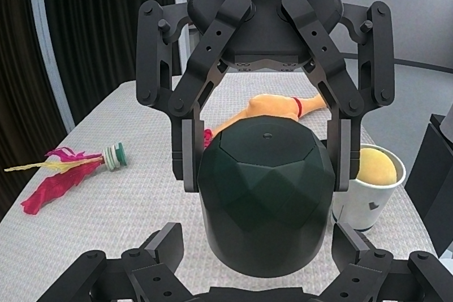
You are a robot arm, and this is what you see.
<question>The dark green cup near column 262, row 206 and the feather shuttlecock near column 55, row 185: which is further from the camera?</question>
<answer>That would be the feather shuttlecock.</answer>
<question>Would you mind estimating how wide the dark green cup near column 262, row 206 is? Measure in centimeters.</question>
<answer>6.3 centimeters wide.</answer>
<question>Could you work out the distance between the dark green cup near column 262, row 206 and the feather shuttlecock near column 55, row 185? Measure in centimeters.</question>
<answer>Close to 38.1 centimeters.</answer>
